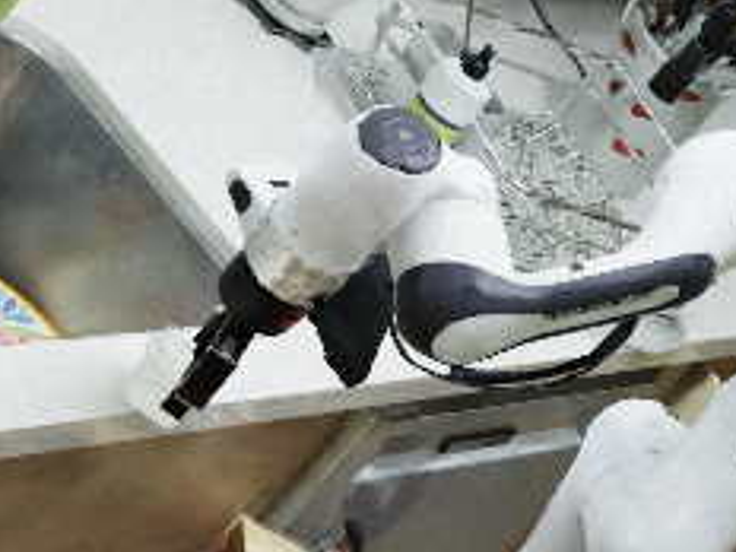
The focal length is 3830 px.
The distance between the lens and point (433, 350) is 304 cm.
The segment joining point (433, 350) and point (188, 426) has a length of 41 cm.
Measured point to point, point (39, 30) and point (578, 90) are 78 cm apart.
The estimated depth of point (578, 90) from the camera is 426 cm.
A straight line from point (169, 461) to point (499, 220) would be 52 cm long.
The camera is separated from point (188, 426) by 338 cm.
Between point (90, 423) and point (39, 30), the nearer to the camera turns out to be point (90, 423).
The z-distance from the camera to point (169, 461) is 346 cm.
